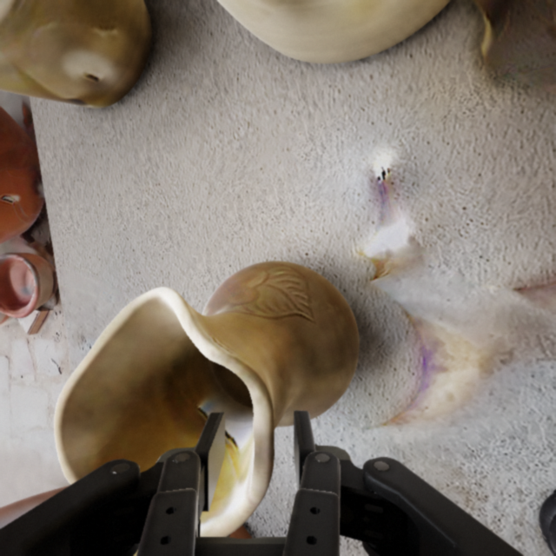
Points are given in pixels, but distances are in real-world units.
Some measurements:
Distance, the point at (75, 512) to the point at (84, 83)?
18.4 in
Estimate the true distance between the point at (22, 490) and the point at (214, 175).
41.5 in
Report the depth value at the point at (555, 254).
12.2 in
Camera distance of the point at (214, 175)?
16.7 in
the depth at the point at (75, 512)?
3.4 in
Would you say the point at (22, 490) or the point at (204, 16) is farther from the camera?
the point at (22, 490)
